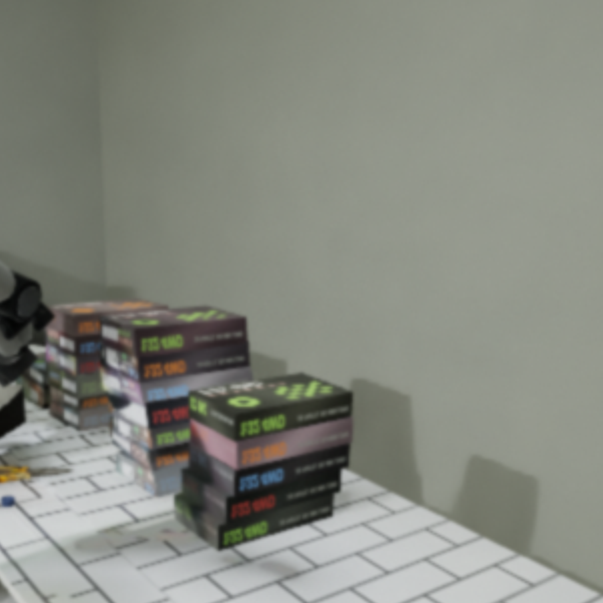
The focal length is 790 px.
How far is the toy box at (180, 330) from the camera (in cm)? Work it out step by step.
Physical size ≈ 24.5 cm
Opposite edges: (100, 338), (246, 324)
Apparent size = √((246 - 100)² + (338 - 324)²) = 147 px
Distance = focal length · physical size / apparent size = 790 · 24.5 / 147 = 131.7 cm
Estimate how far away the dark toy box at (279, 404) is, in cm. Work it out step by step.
Physical size ≈ 23.9 cm
Opposite edges: (192, 419), (352, 393)
Apparent size = √((352 - 192)² + (419 - 393)²) = 162 px
Distance = focal length · physical size / apparent size = 790 · 23.9 / 162 = 116.5 cm
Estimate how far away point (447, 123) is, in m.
1.581
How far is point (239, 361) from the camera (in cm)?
134.4
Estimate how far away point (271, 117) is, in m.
1.898
